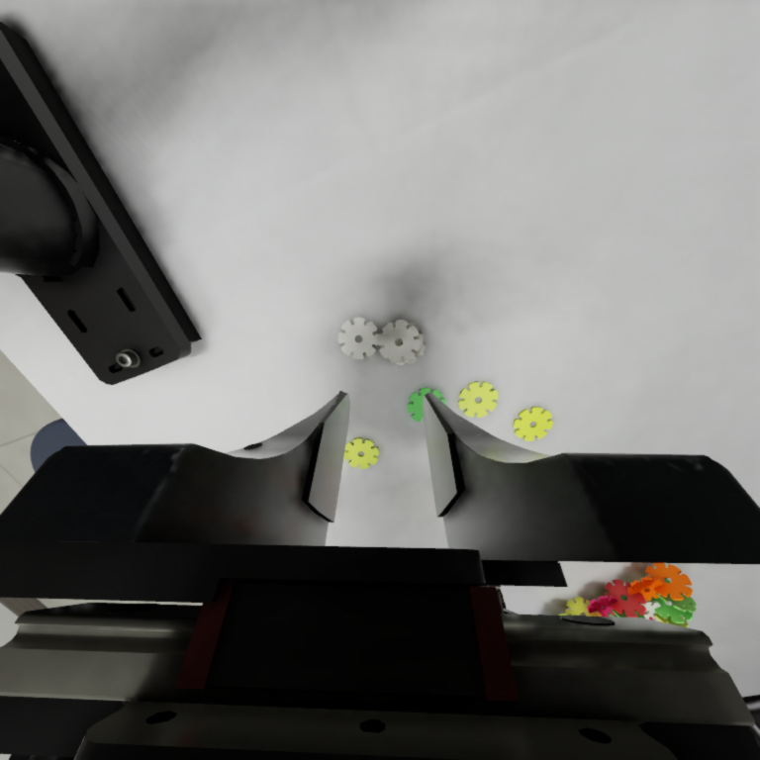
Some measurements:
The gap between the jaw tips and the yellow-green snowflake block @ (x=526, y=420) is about 13.7cm.
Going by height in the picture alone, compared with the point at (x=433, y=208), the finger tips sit lower.
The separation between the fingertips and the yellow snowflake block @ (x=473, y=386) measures 8.9cm.
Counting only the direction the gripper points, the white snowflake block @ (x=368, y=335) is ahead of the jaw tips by 5.7cm.
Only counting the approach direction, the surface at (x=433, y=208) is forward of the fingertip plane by 10.6cm.
